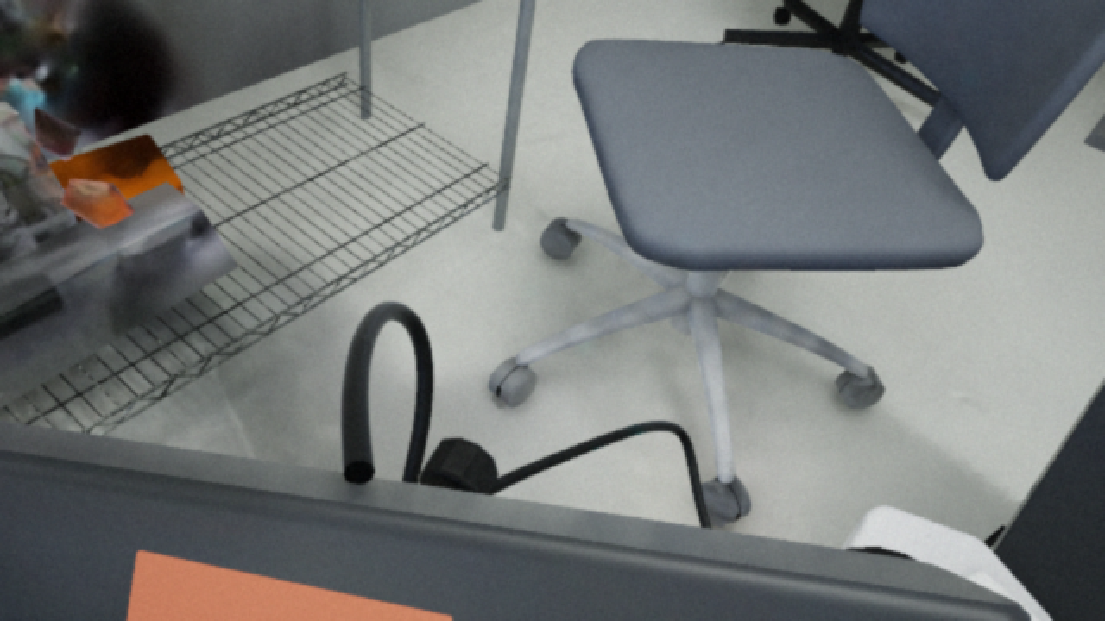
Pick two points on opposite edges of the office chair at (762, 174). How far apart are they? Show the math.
Real size ≈ 54.8 cm
Endpoints: (576, 52), (908, 270)
Size in pixels = √((908 - 576)² + (270 - 52)²) = 397 px
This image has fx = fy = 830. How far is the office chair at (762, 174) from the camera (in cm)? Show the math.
Distance from the camera = focal length · real size / size in pixels = 830 · 54.8 / 397 = 114.6 cm
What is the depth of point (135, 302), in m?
1.063
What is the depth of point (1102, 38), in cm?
85.1
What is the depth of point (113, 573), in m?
0.093
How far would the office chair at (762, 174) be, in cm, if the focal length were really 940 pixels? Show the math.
Distance from the camera = focal length · real size / size in pixels = 940 · 54.8 / 397 = 129.8 cm
